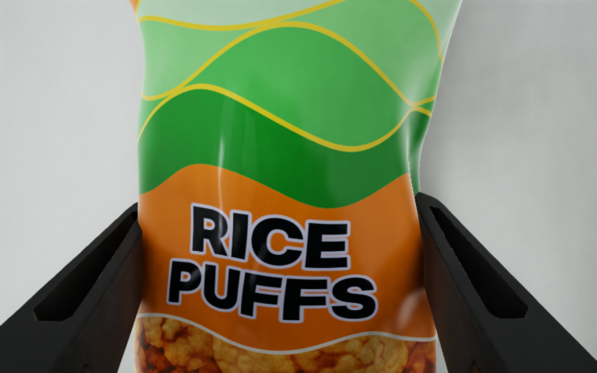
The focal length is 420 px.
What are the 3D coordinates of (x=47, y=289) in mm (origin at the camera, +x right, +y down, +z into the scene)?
(-52, 21, 87)

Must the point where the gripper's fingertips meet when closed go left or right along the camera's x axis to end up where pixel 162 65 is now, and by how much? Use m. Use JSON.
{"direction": "left", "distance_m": 0.031}

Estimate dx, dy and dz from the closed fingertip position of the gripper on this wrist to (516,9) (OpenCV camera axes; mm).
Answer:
(91, -78, 41)

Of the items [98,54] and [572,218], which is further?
[98,54]

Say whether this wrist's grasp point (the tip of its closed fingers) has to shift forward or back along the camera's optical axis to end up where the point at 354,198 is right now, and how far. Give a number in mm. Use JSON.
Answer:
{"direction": "back", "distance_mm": 35}

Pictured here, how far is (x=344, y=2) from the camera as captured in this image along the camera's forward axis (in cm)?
9.2

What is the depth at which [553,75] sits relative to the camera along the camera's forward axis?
168 millimetres

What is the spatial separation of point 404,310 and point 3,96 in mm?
205

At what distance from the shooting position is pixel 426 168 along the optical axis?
0.175m

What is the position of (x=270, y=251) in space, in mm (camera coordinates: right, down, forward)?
(-6, 14, 93)

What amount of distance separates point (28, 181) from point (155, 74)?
13.2 cm

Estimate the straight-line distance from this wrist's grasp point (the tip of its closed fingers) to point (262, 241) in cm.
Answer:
3.7

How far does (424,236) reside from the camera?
11.0 cm

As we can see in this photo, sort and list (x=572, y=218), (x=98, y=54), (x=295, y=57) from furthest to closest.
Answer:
(x=98, y=54)
(x=572, y=218)
(x=295, y=57)

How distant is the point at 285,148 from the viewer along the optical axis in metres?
0.090

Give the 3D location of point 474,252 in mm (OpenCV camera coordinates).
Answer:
(42, 16, 99)

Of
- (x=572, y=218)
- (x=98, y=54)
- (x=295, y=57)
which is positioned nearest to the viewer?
(x=295, y=57)

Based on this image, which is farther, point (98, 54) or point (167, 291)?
point (98, 54)

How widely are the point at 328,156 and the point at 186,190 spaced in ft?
0.114

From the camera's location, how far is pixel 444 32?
0.110 meters

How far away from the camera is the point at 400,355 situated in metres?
0.104

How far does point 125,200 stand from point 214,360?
0.383 feet

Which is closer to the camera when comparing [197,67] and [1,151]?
[197,67]

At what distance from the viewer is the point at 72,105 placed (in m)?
0.195

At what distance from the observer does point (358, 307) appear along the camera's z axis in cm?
9.5

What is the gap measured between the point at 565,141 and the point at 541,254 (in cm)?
4.6

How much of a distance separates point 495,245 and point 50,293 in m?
0.157
